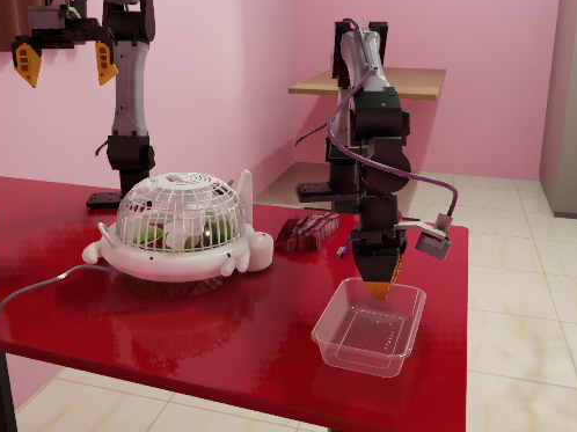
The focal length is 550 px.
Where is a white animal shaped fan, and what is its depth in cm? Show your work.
Location: (206, 246)
Opposite edges: (99, 229), (252, 224)
Size in the image = √((252 - 99)² + (229 - 224)²) = 153 px
True size ≈ 24.7 cm
Distance = focal length × true size / size in the image = 550 × 24.7 / 153 = 88.8 cm
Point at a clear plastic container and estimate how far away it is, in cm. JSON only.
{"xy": [365, 312], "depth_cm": 78.0}
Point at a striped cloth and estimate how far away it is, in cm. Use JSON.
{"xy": [291, 239], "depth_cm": 97.8}
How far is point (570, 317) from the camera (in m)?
2.104
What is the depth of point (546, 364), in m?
1.831
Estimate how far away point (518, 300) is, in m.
2.227
